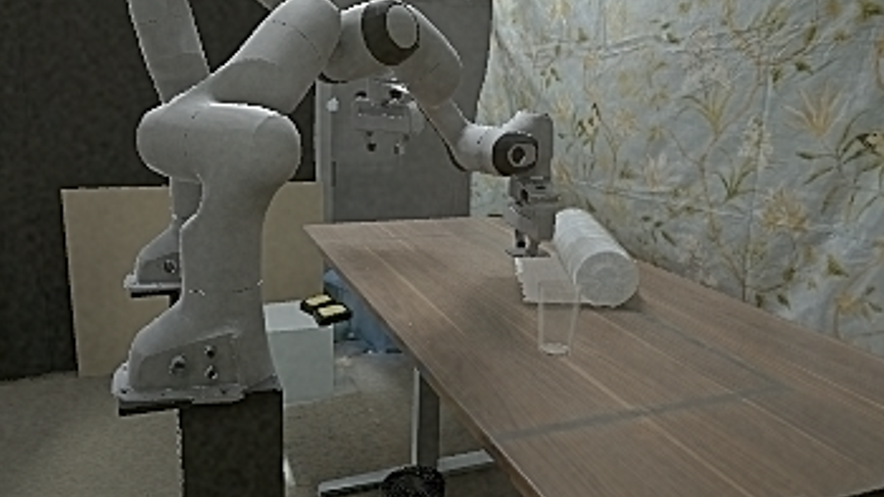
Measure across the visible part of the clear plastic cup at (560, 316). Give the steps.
True size ≈ 12.4 cm
Opposite edges: (560, 280), (560, 355)
Apparent size = 355 - 280 = 75 px
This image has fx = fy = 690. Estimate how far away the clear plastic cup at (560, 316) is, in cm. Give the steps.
Depth = focal length · true size / apparent size = 690 · 12.4 / 75 = 114.1 cm
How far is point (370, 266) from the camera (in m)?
1.595
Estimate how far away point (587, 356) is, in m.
1.104
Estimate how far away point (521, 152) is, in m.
1.335
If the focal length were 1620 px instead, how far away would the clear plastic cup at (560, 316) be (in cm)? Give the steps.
Depth = focal length · true size / apparent size = 1620 · 12.4 / 75 = 267.8 cm
